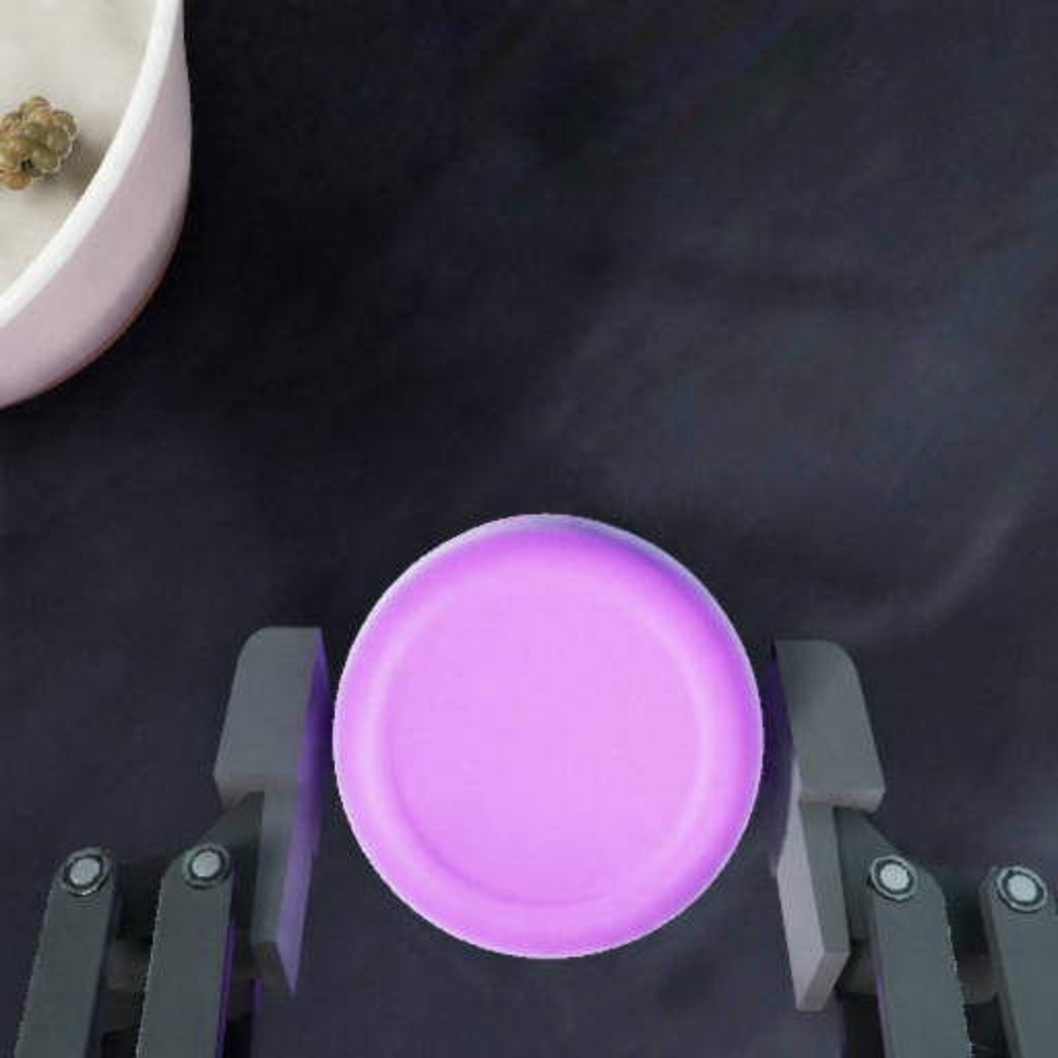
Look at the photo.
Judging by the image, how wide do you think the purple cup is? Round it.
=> 4 cm
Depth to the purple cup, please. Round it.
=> 12 cm
